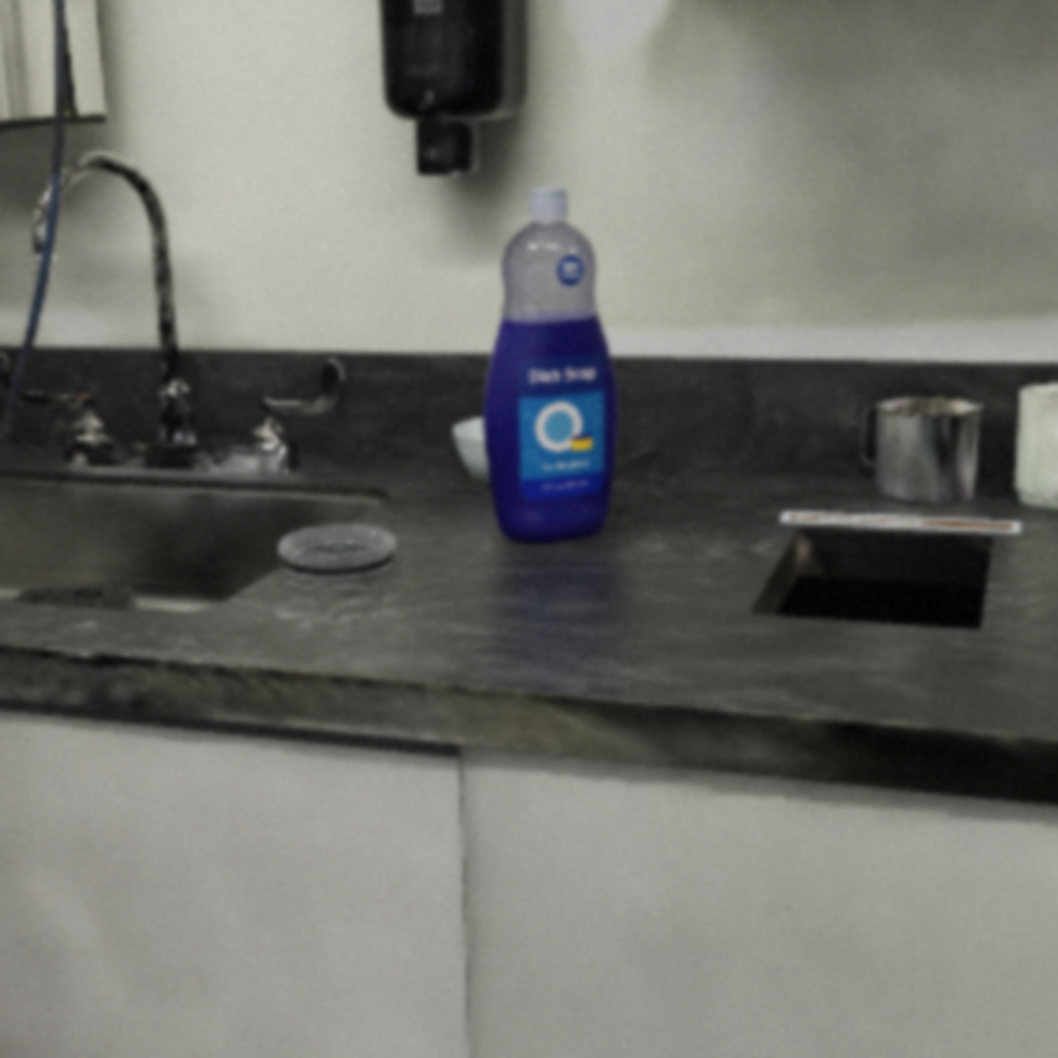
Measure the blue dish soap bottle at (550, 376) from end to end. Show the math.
Actual size: about 24.4 cm
Endpoints: (550, 220), (550, 542)
Size in pixels = 542 - 220 = 322 px
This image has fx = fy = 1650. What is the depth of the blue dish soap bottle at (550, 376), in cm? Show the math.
Depth = focal length * actual size / size in pixels = 1650 * 24.4 / 322 = 125.0 cm
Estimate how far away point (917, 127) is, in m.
1.378
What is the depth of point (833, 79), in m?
1.390
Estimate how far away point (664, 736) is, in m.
0.948
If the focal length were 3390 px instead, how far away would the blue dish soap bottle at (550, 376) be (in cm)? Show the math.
Depth = focal length * actual size / size in pixels = 3390 * 24.4 / 322 = 256.9 cm
